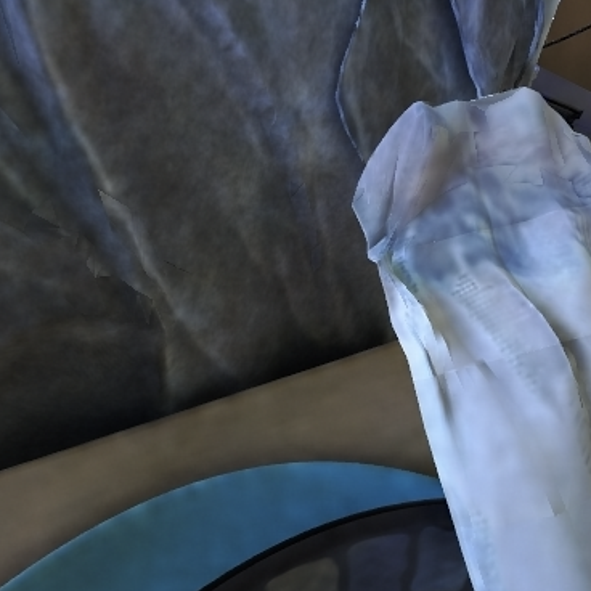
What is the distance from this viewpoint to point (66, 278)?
0.122 m

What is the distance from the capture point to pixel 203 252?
0.143 meters

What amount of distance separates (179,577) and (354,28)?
18.4 centimetres

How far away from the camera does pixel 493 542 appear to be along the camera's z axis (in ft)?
0.185

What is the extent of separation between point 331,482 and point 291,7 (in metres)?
0.157

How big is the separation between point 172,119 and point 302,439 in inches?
4.90

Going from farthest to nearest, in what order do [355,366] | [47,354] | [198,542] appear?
[355,366] → [47,354] → [198,542]

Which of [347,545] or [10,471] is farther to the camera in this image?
[10,471]

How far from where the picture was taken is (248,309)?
0.159 metres

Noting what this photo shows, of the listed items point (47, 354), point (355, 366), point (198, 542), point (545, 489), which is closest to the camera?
point (545, 489)

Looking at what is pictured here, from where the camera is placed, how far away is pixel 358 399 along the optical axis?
0.154 m

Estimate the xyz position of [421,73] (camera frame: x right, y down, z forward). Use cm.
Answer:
(4.9, -8.5, 14.2)

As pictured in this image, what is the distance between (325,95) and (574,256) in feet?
0.334

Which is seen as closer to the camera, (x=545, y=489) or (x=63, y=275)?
(x=545, y=489)

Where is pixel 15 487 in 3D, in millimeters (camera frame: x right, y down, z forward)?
(-97, 67, 125)

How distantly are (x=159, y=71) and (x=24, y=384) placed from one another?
118mm

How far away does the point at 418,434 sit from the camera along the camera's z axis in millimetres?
144

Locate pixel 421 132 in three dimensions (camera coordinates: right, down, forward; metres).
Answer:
(0.024, -0.031, 0.070)

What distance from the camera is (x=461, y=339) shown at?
0.065m

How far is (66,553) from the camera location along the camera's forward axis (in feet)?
0.318

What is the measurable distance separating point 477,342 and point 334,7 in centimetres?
12.5

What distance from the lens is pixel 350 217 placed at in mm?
160

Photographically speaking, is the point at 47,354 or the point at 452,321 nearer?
the point at 452,321
